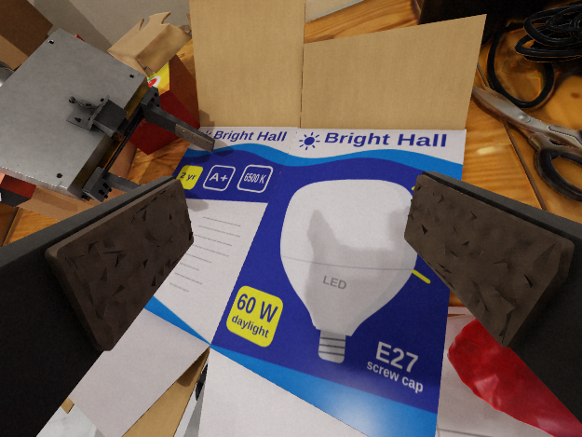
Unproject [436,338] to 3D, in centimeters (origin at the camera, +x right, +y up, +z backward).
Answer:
(10.3, -8.5, -16.1)

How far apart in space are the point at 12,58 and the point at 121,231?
58.9 cm

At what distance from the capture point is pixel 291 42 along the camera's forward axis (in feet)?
0.885

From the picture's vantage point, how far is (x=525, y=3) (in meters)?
0.227

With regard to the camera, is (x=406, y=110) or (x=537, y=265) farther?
(x=406, y=110)

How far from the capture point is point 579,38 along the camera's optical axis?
0.185m

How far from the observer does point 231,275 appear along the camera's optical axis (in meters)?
0.236

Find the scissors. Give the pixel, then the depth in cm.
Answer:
[577, 143], 18.0 cm

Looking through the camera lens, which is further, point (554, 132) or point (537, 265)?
point (554, 132)

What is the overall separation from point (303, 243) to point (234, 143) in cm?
19.1

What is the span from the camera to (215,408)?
0.176 metres

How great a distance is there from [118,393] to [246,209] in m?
0.189

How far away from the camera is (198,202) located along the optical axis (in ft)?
0.972

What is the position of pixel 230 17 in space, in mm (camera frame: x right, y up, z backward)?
(-79, 264, -295)

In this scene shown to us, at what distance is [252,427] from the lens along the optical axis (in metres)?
0.165

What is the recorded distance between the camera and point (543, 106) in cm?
20.8

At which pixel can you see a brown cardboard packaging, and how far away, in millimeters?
[168,39], 346 millimeters

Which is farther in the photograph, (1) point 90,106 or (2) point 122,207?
(1) point 90,106

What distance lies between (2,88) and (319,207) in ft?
1.000
